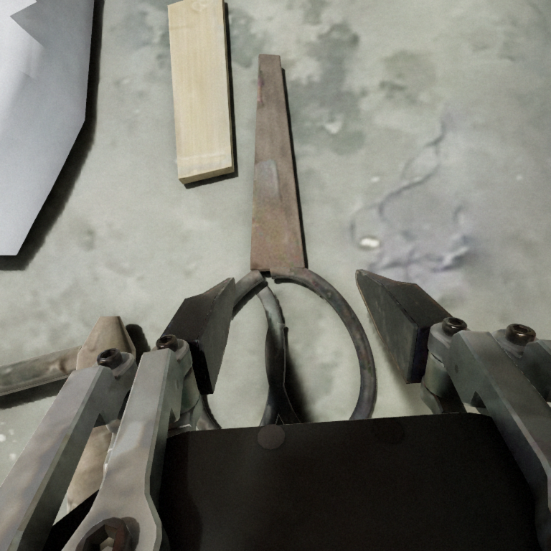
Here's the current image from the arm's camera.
Prompt: If I'm looking through this camera, how far away is the scissors at <278, 232>? Measure in centimeters. Digits only.
Response: 16.9

Prompt: Tell me the distance from the viewpoint to the spot at pixel <67, 120>. Measure in centimeters. Digits only.
Response: 17.9

Prompt: closer one? the spot at pixel <220, 65> / the spot at pixel <184, 416>
Response: spot at pixel <184, 416>

Prompt: Could you check if the spot at pixel <133, 421> is closer to the camera than 10 cm? Reply YES or NO.
Response: YES

Prompt: Depth to the small wooden strip at <206, 151>, please. Measure in centimeters. Digits only.
Response: 17.7

Prompt: How far into the scene is the spot at pixel <450, 431>, counting from the camera? Measure in centimeters. Digits only.
Response: 4.5

